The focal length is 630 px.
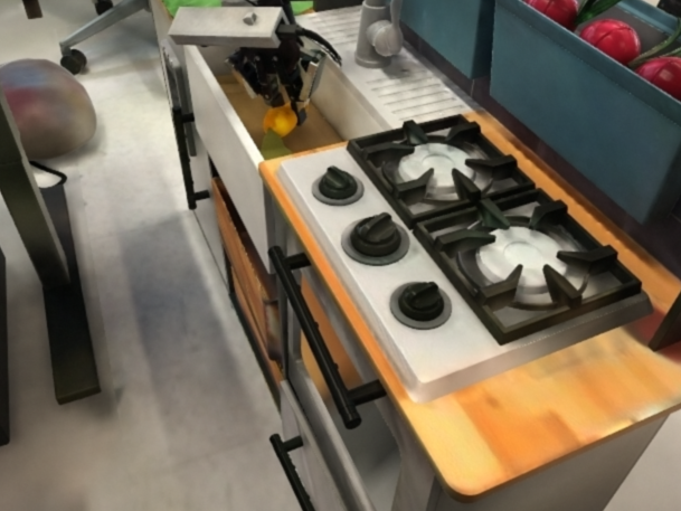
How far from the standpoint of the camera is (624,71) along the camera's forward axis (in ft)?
1.565

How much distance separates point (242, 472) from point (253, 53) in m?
0.647

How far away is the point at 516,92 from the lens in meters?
0.626

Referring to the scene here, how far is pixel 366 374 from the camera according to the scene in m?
0.585

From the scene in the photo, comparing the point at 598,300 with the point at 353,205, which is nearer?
the point at 598,300

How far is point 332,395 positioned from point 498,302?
15.7 cm

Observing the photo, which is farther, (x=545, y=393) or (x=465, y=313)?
(x=465, y=313)

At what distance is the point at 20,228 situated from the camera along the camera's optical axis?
114.2cm

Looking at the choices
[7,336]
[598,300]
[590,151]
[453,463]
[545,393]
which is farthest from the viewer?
[7,336]

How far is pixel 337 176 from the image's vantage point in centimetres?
58.7

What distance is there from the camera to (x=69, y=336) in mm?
1174

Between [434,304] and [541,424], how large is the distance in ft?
0.374

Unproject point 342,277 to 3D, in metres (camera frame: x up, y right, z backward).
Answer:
(-0.019, 0.002, -0.531)

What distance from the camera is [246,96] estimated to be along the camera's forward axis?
0.921 meters

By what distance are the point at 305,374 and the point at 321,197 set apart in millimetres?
324

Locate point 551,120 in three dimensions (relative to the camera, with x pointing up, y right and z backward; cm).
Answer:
(12.6, 19.8, -58.8)

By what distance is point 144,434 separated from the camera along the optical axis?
41.99 inches

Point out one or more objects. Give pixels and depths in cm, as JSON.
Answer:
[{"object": "stove knob", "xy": [369, 242], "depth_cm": 53.0}, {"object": "drawer", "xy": [305, 453], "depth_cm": 87.7}, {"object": "toy radish", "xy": [671, 77], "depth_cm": 47.3}]
